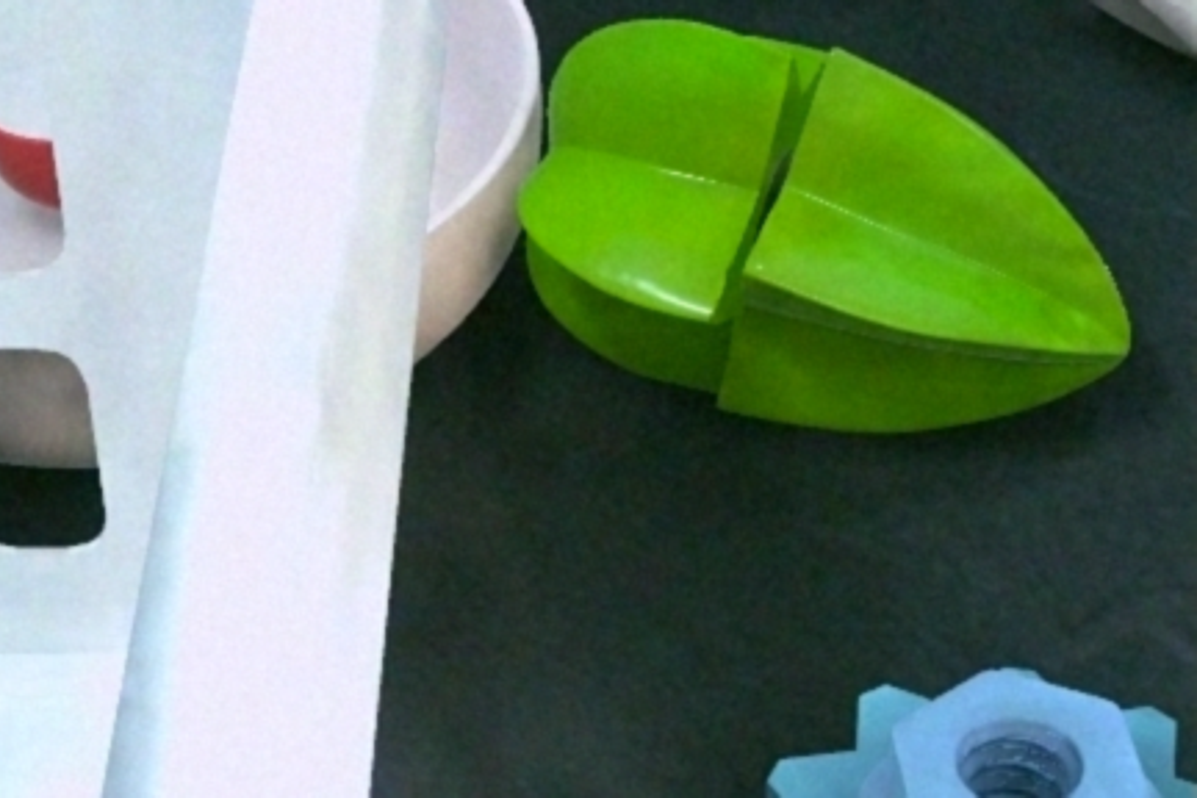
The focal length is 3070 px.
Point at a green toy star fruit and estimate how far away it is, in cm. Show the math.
Pixel: (893, 247)
Edge pixels: (764, 223), (1124, 359)
Span in the image = √((1124 − 764)² + (359 − 223)²) = 385 px
Real span ≈ 4.9 cm
Depth = focal length × real span / span in the image = 3070 × 4.9 / 385 = 39.1 cm
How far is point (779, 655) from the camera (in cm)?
36.9
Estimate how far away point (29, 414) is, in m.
0.381
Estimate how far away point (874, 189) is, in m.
0.383
